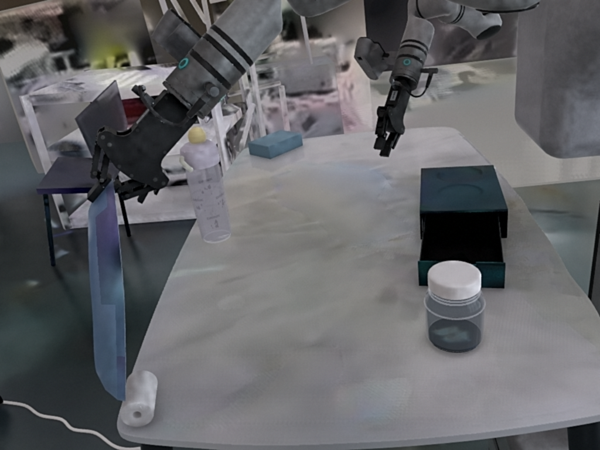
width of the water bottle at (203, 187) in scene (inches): 3
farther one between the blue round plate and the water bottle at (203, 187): water bottle
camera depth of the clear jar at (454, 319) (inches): 28
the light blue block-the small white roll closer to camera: small white roll
